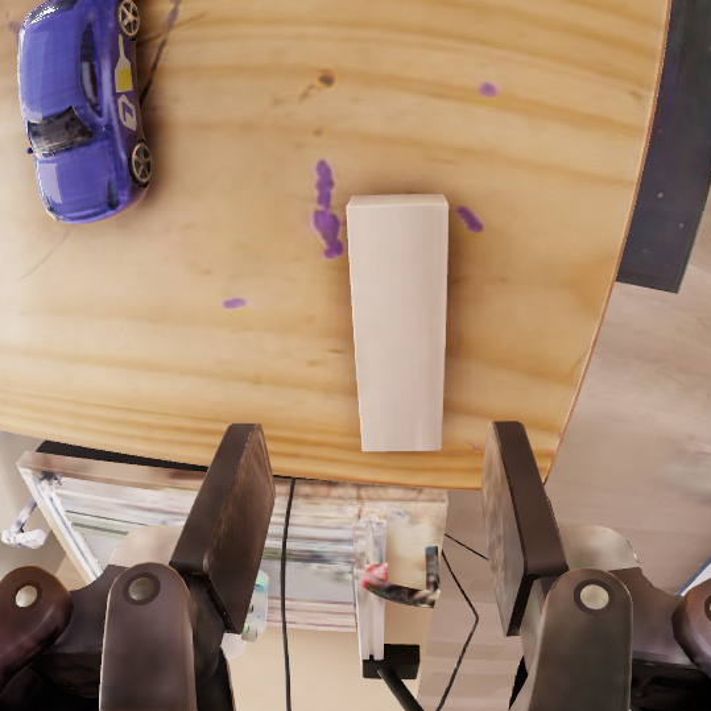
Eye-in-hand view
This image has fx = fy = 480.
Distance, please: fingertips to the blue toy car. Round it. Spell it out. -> Five inches
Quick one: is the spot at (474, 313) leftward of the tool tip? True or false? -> False
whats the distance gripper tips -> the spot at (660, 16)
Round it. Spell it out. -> Five inches
